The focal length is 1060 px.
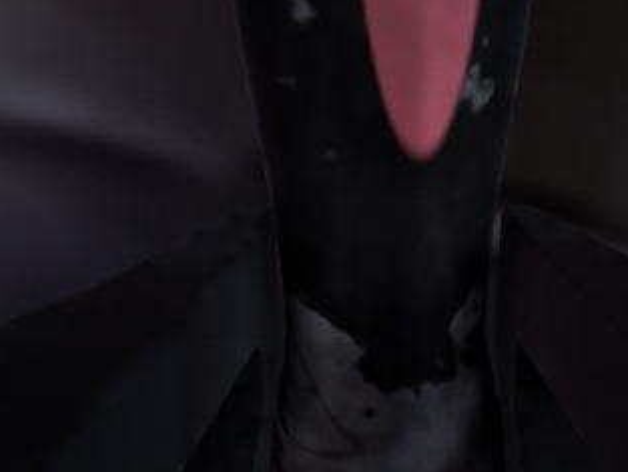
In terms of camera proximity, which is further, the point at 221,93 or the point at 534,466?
the point at 221,93

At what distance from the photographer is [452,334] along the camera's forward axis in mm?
95

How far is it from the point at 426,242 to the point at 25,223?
0.281 feet

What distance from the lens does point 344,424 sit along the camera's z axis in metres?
0.098

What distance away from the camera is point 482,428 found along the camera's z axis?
0.100 meters

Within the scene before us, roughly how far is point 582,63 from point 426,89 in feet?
0.209

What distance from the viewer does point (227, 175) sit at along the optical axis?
0.497ft

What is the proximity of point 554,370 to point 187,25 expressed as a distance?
0.088 meters

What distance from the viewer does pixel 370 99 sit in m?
0.084

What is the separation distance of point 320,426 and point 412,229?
22mm

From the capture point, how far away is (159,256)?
77 millimetres

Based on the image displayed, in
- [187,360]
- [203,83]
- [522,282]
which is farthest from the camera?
[203,83]

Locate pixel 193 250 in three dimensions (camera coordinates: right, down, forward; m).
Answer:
(-0.009, 0.001, 0.079)

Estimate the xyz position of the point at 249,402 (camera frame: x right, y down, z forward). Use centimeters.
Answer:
(-0.5, 1.4, 9.1)

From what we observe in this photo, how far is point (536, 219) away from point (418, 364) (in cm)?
1.7

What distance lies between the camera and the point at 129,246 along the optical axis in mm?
157

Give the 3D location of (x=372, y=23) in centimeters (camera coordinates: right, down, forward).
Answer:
(0.4, -1.6, 8.1)

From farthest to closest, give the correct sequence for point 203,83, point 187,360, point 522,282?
point 203,83, point 522,282, point 187,360

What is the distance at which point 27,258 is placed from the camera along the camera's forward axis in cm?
16.0

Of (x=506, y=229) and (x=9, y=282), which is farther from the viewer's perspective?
(x=9, y=282)

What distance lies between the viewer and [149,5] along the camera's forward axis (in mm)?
145

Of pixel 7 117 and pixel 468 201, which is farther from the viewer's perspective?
pixel 7 117
